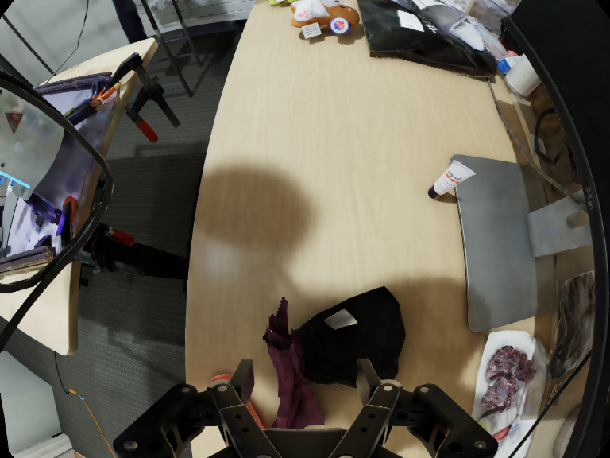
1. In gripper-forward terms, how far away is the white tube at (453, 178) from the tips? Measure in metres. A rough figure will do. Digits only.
0.09
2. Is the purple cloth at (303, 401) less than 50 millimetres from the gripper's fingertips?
Nope.
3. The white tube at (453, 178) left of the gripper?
Nope.
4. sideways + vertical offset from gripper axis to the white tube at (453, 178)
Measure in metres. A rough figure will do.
0.17 to the right, 0.16 up
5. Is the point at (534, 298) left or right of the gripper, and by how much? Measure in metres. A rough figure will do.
0.35 to the right
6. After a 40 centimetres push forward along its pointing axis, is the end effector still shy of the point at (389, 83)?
Nope.
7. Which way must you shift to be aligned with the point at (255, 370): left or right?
left
